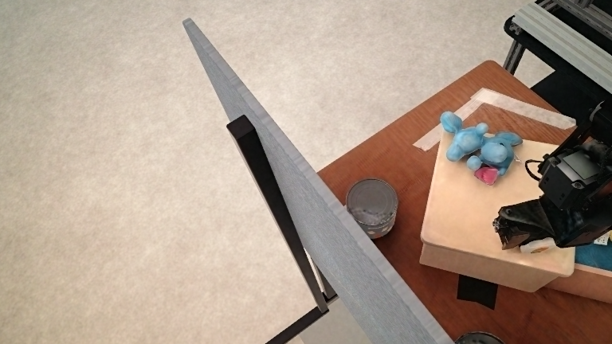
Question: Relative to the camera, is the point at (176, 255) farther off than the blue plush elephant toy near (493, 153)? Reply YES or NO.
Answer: YES.

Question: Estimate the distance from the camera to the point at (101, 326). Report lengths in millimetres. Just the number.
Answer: 1223

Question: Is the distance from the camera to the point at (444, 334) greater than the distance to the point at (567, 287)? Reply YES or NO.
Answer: NO.

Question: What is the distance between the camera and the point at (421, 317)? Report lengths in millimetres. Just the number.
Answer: 257

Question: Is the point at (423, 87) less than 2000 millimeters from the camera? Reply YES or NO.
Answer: YES.

